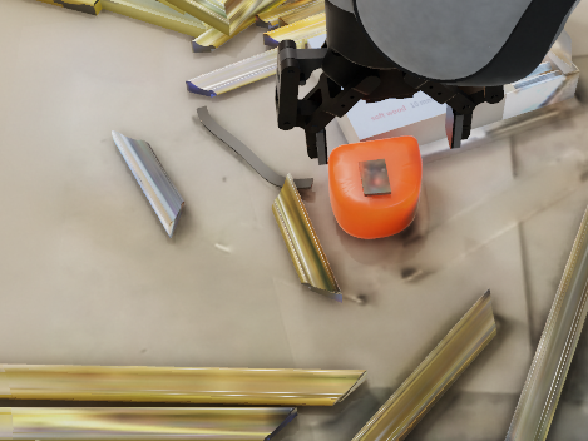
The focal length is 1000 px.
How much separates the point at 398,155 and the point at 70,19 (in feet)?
1.175

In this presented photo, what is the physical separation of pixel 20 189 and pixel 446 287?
13.67 inches

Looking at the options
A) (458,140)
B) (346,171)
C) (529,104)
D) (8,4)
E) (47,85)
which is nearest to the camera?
(458,140)

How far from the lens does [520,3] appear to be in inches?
15.17

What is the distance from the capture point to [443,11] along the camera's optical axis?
15.62 inches

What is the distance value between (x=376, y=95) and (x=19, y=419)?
12.69 inches

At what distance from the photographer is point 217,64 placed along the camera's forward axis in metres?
0.872

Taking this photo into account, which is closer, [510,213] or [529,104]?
[510,213]

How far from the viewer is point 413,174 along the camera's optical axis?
738 millimetres

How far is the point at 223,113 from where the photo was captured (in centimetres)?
83.7

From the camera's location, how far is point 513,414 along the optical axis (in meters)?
0.663

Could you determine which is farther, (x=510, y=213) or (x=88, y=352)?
(x=510, y=213)

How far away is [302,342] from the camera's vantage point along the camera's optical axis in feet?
2.305

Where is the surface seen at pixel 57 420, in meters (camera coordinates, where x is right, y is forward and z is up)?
(-0.160, 0.666, -0.135)

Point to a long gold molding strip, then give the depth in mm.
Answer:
(141, 378), 681 mm

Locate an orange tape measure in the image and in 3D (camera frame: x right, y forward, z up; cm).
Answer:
(365, 169), at (5.2, 73.8, 3.7)

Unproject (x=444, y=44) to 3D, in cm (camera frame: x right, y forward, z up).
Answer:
(6.0, 40.8, 7.1)

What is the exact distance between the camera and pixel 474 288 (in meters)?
0.721

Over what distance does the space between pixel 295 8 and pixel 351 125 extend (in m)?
0.167
